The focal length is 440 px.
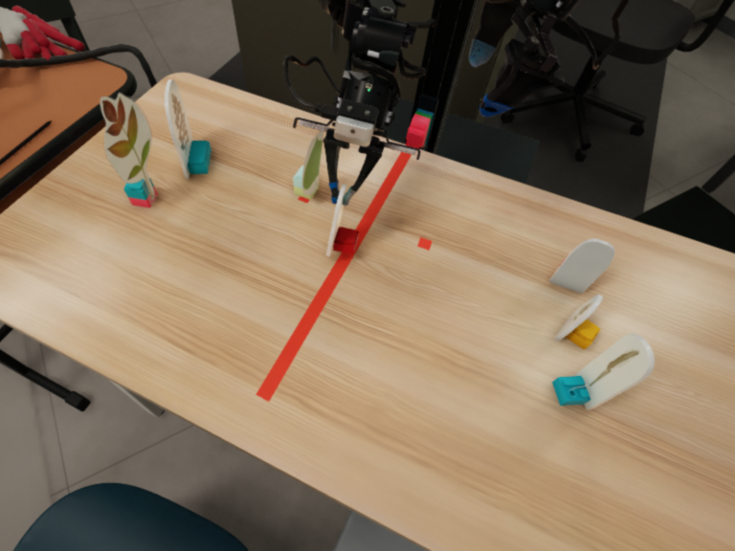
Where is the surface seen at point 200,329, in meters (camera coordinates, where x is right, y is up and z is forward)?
(-0.234, -0.075, 0.595)

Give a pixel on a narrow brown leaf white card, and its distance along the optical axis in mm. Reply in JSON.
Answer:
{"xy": [614, 373], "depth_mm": 520}

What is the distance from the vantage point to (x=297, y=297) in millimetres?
635

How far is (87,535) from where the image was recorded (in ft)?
2.27

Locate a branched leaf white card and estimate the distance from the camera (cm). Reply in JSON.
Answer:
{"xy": [178, 121], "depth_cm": 68.7}

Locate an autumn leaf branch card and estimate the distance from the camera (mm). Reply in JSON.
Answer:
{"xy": [126, 121], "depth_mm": 596}

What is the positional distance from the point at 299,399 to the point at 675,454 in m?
0.47

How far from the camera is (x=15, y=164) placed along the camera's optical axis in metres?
0.72

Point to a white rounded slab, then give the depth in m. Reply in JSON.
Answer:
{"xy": [595, 264], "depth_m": 0.630}

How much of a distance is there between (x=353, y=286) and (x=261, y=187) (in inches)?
9.96

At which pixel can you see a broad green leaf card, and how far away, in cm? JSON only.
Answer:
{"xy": [309, 175], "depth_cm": 68.4}

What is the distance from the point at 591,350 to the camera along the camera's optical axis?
24.81 inches

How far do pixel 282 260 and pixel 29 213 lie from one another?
0.43 m

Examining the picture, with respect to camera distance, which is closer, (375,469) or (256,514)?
(375,469)

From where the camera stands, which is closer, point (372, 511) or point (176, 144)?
point (372, 511)

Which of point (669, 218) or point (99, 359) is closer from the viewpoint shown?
point (99, 359)

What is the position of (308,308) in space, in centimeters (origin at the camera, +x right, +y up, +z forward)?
(-8.6, -4.8, 62.8)

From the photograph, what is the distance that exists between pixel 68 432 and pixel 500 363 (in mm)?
1229

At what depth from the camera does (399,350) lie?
1.982ft

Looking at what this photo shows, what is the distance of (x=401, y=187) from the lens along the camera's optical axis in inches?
30.52

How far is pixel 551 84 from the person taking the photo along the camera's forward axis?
1.448 ft

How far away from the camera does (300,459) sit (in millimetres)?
516
